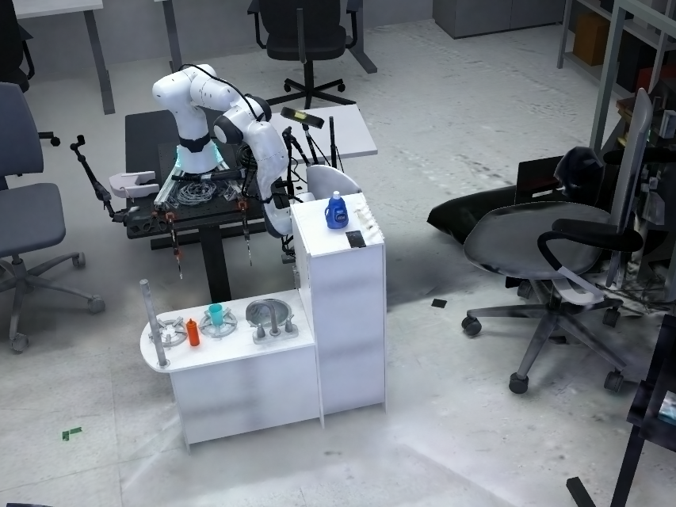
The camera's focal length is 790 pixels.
<question>Depth of the office chair at pixel (9, 226) from the viewer, in metres? Reply in plain English.</question>
<answer>Measured from the camera, the office chair at pixel (9, 226) is 3.30m away.</answer>
<question>More than 6m between the camera and the coiled grey cable at pixel (205, 195)? Answer yes or no.</question>
<answer>No.</answer>
<question>How far is the blue bottle at pixel (333, 216) from where the picture was taken, in metres? Reply in plain English.</question>
<answer>The z-distance from the camera to the blue bottle at pixel (333, 216) is 2.55m.</answer>
<question>Depth-wise, the white forked bracket at pixel (141, 191) or pixel (670, 390): which comes first? Reply in plain English.</question>
<answer>Looking at the white forked bracket at pixel (141, 191) and pixel (670, 390), what sits nearer the lens is pixel (670, 390).</answer>
